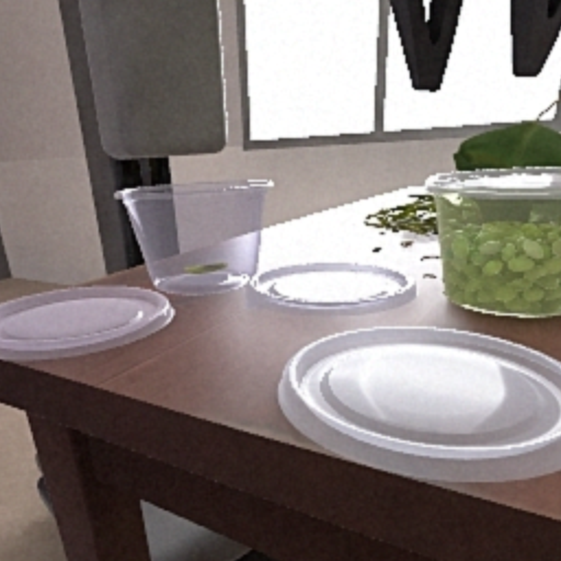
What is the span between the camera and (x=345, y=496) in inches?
6.25

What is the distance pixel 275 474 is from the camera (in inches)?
6.76

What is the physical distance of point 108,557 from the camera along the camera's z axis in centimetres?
33.7

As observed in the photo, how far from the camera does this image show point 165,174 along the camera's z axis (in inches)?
31.83

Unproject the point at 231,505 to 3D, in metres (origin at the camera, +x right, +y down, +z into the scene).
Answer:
(-0.029, 0.131, 0.259)

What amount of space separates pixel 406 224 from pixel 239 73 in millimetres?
1663

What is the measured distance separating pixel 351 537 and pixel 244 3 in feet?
6.83

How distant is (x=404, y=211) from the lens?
0.57 meters

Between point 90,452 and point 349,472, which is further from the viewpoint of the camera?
point 90,452

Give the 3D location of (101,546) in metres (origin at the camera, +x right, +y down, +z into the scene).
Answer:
(-0.138, 0.205, 0.331)

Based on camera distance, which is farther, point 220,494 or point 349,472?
point 220,494

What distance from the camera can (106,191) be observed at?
2.609ft

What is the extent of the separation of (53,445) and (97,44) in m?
0.52

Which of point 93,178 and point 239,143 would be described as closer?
point 93,178

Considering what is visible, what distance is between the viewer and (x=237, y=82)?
6.776 ft

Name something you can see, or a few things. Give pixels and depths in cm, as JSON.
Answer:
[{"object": "clear tub", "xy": [502, 259], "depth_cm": 27.3}, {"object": "translucent lid", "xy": [537, 402], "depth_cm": 18.0}]

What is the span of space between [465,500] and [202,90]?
668 mm

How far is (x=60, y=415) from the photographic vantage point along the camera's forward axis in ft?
0.76
